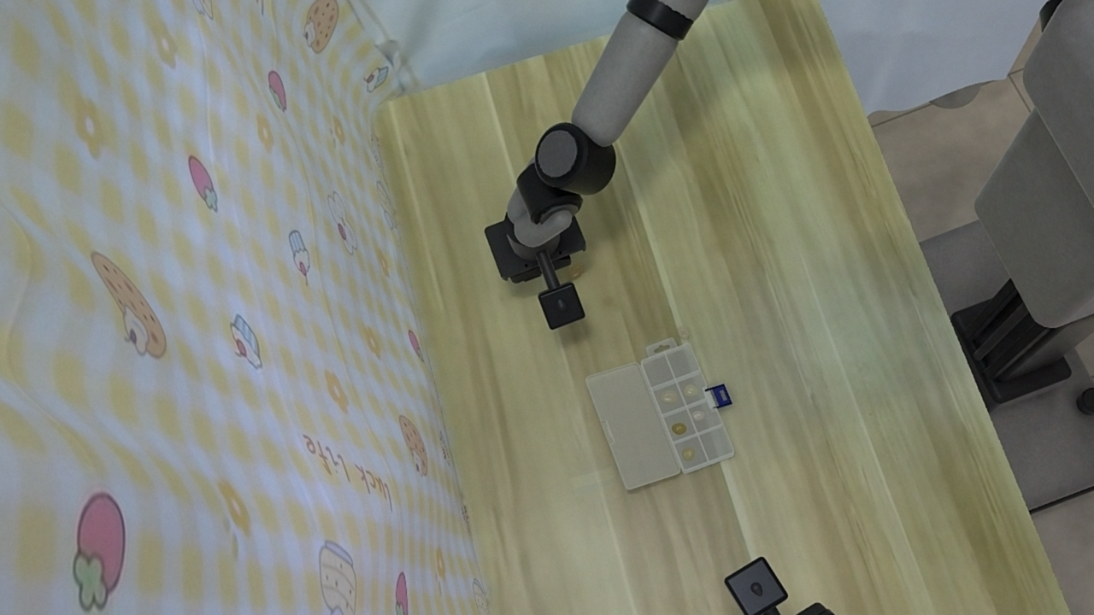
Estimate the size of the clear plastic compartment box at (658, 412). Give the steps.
Physical span ≈ 15.3 cm
Edge pixels: (604, 433), (725, 388)
Span in pixels = sqrt((725 - 604)^2 + (433 - 388)^2) = 129 px
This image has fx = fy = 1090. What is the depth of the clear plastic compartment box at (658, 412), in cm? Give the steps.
Distance = focal length * physical span / span in pixels = 1090 * 15.3 / 129 = 129.3 cm
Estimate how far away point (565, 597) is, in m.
1.214
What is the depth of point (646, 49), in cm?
101.9
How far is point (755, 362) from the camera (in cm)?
127.0
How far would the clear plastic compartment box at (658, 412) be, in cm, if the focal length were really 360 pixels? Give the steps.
Distance = focal length * physical span / span in pixels = 360 * 15.3 / 129 = 42.7 cm
